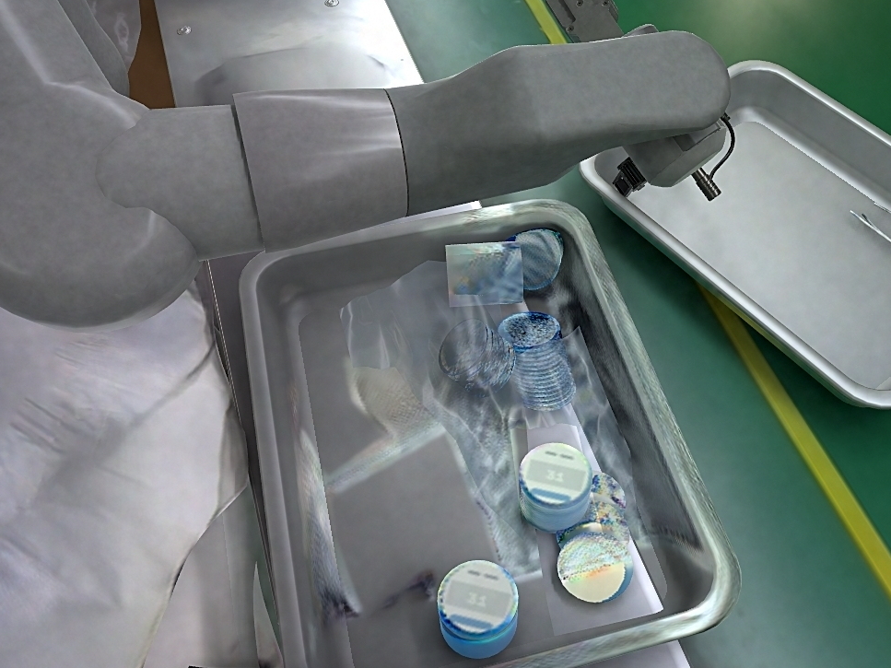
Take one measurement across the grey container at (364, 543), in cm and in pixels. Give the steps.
Physical span ≈ 27.5 cm
Opposite edges: (264, 503), (663, 391)
Span in pixels = √((663 - 264)² + (503 - 391)²) = 414 px
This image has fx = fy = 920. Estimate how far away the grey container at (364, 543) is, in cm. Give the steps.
Depth = focal length · physical span / span in pixels = 920 · 27.5 / 414 = 61.1 cm
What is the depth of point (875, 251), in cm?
82.7
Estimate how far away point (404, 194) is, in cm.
50.4
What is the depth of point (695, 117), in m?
0.517
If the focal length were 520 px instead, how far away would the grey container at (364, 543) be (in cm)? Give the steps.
Depth = focal length · physical span / span in pixels = 520 · 27.5 / 414 = 34.5 cm
